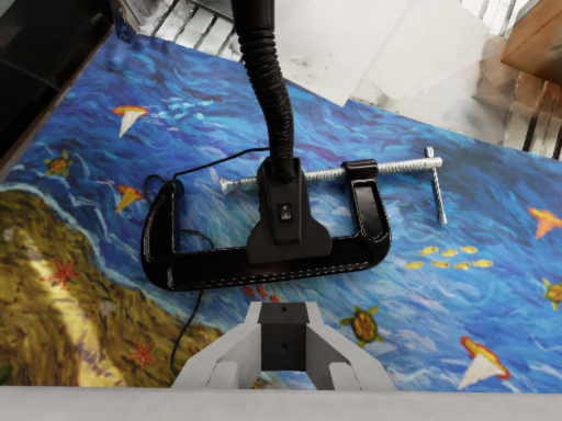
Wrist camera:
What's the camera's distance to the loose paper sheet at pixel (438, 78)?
27.6 cm.
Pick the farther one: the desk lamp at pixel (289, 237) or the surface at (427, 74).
The surface at (427, 74).
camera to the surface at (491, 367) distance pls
21.3 cm.
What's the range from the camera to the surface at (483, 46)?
28.4 cm.
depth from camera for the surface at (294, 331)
6.5 cm.
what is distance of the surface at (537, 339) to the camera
21.7 cm.
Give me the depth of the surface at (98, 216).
25.2 cm.
